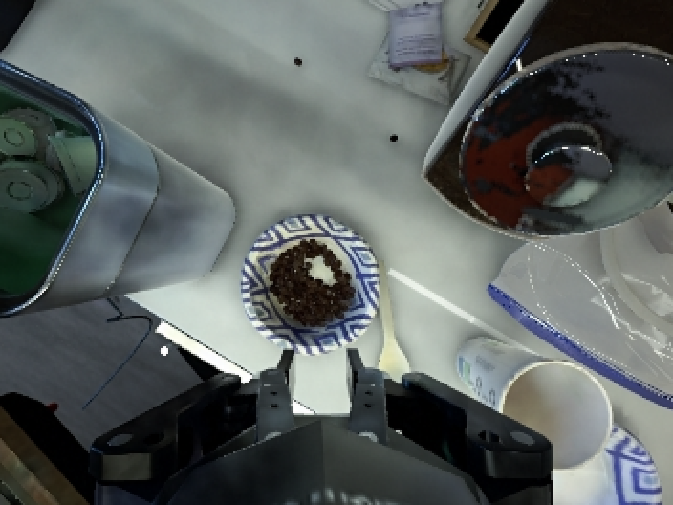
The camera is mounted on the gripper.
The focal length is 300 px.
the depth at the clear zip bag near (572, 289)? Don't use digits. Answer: twelve inches
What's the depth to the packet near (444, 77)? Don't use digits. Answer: fourteen inches
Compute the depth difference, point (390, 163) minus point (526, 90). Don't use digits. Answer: seven inches
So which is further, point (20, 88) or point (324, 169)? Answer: point (324, 169)
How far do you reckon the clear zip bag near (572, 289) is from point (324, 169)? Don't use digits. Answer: eleven inches
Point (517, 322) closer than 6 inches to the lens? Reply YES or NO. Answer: NO
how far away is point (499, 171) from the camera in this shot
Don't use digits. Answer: nine inches
